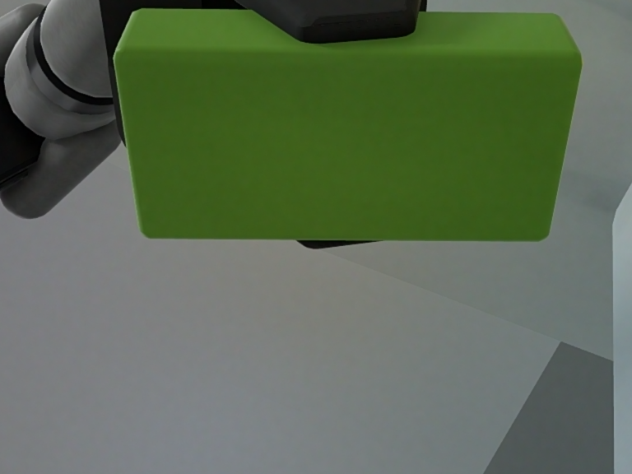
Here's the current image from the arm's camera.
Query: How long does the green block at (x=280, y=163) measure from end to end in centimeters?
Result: 5.7
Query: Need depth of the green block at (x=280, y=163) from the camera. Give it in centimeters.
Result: 11.7
